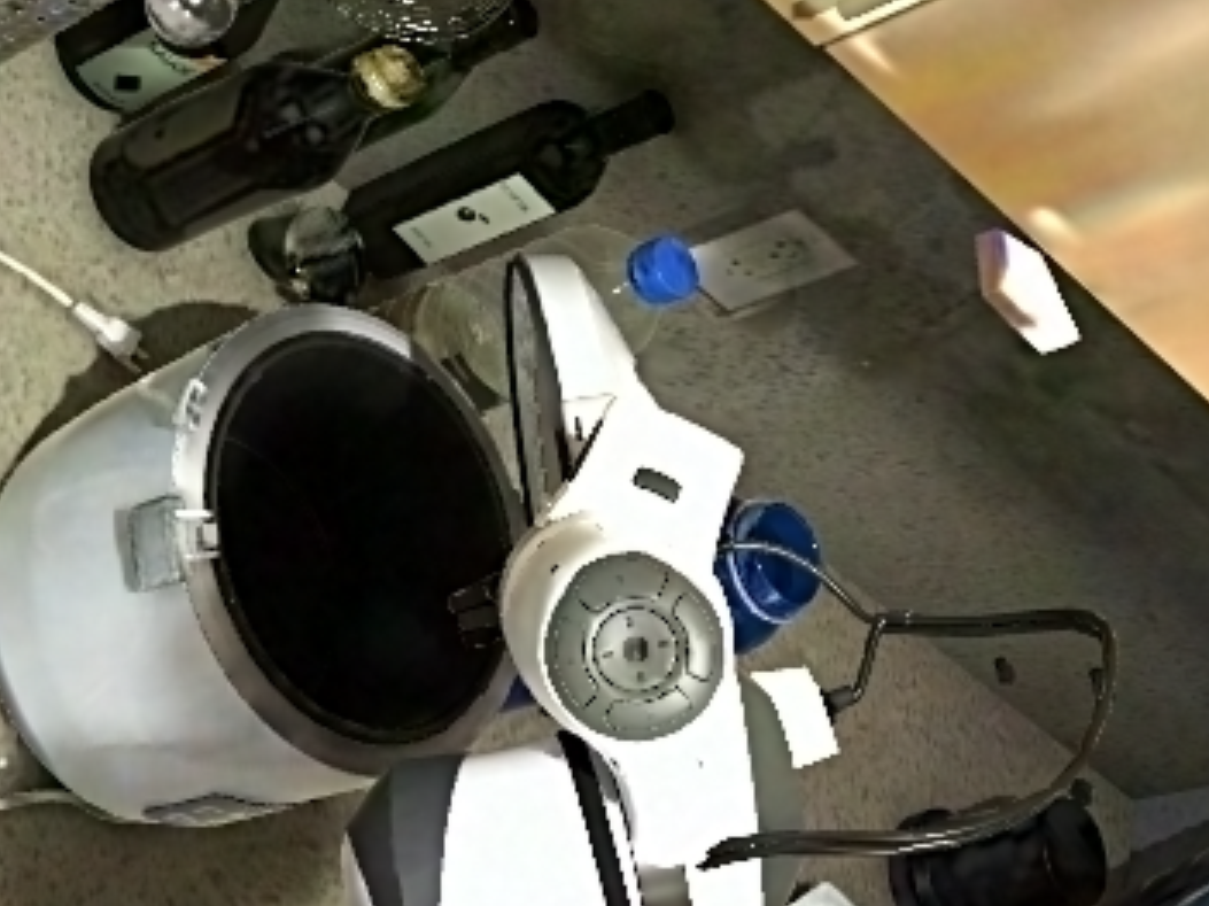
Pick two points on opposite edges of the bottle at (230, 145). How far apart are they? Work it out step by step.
Physical size ≈ 8.5 cm
Endpoints: (205, 86), (259, 212)
Apparent size = sqrt((259 - 205)^2 + (212 - 86)^2) = 137 px
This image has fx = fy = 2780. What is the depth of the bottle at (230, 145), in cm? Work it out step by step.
Distance from the camera = focal length * physical size / apparent size = 2780 * 8.5 / 137 = 172.5 cm
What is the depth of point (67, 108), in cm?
179.5
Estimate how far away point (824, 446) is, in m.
2.078
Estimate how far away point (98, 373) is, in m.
1.746
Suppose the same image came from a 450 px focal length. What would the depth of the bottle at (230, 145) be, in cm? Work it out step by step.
Distance from the camera = focal length * physical size / apparent size = 450 * 8.5 / 137 = 27.9 cm
